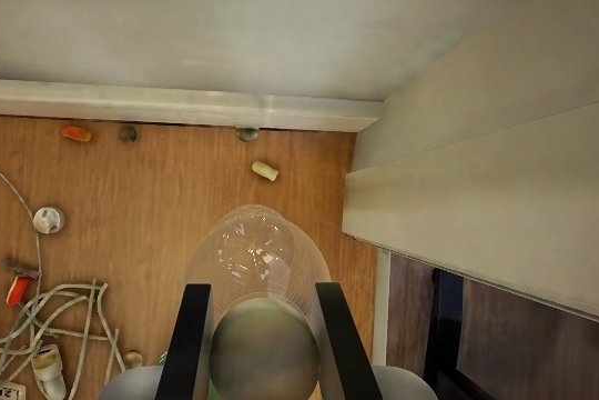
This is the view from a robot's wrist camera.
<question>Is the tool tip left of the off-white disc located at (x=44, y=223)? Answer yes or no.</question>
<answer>No.</answer>
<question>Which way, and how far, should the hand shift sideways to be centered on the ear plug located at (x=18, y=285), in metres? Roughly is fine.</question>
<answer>Left by 0.22 m.</answer>
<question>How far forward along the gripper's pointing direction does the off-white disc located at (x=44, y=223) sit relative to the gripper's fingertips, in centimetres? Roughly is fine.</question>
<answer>21 cm.</answer>
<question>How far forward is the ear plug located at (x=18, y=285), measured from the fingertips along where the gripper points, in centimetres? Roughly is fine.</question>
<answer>19 cm.</answer>
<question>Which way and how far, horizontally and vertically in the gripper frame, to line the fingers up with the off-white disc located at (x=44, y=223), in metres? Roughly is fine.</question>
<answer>Left by 0.20 m, then down by 0.08 m.</answer>
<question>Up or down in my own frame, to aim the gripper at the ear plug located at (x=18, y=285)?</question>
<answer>Down.</answer>
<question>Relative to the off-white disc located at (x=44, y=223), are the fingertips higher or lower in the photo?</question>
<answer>Lower.</answer>
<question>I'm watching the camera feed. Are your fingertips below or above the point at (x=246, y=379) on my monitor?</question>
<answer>Above.</answer>
